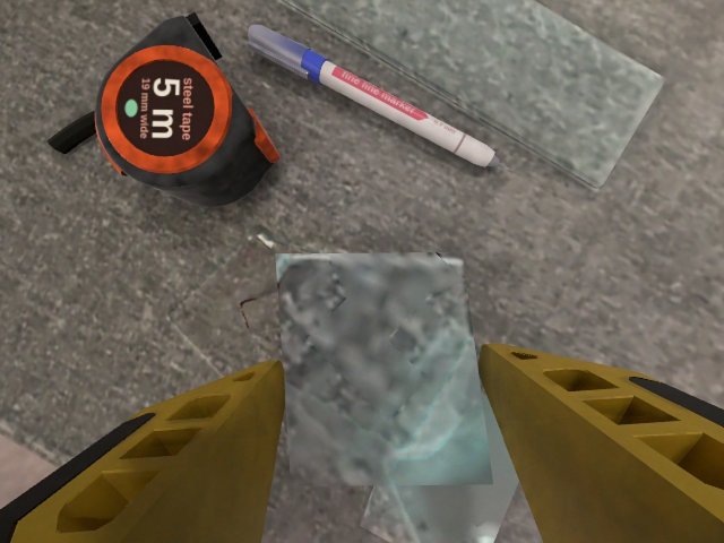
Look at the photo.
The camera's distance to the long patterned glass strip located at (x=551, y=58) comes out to 14cm.
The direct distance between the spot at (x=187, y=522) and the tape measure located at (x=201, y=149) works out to 11cm.
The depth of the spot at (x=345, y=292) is 9cm.
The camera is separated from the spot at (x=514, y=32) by 14cm.
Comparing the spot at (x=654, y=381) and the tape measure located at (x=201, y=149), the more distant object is the tape measure located at (x=201, y=149).
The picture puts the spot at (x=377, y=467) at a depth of 9cm.
